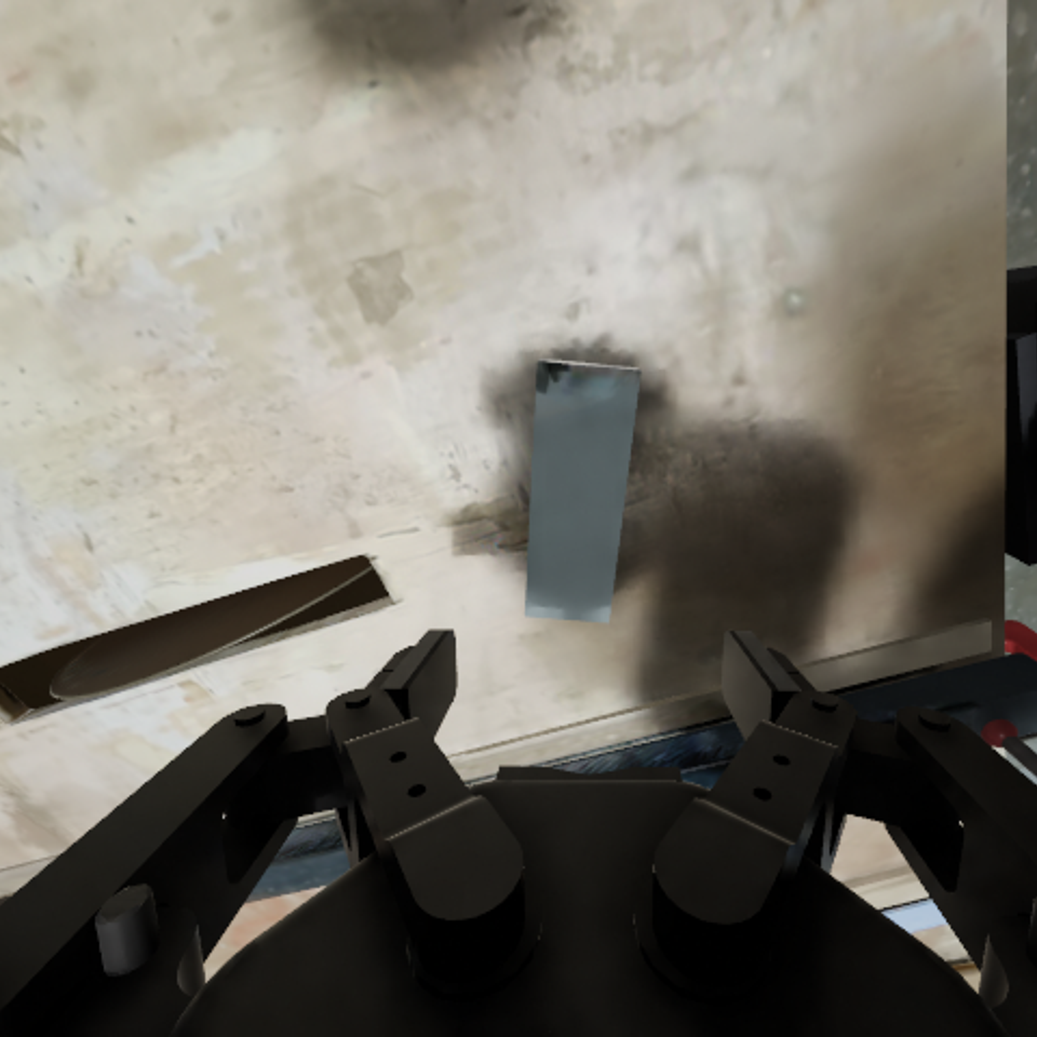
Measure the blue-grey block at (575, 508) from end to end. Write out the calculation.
Real size ≈ 14.5 cm
Edge pixels: (565, 619), (589, 363)
Size in pixels = √((589 - 565)² + (619 - 363)²) = 257 px
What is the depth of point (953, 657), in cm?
31.2
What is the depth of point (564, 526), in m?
0.263
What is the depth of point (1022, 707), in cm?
28.9
